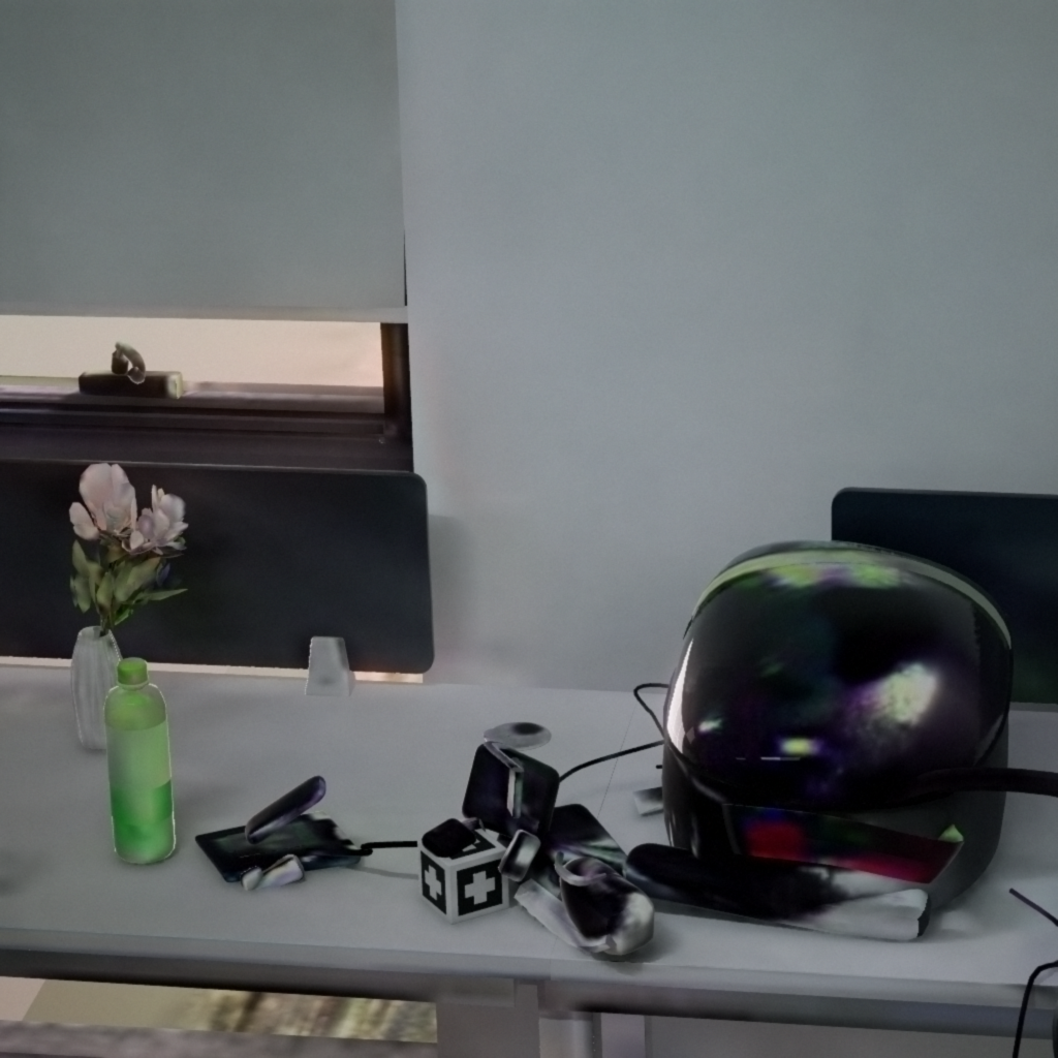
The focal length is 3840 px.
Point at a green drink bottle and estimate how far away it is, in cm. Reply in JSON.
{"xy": [139, 821], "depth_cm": 383.2}
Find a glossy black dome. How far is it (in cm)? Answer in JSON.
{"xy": [816, 650], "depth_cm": 371.1}
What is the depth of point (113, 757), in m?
3.816
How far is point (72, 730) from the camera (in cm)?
415.5
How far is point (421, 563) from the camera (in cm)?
416.0
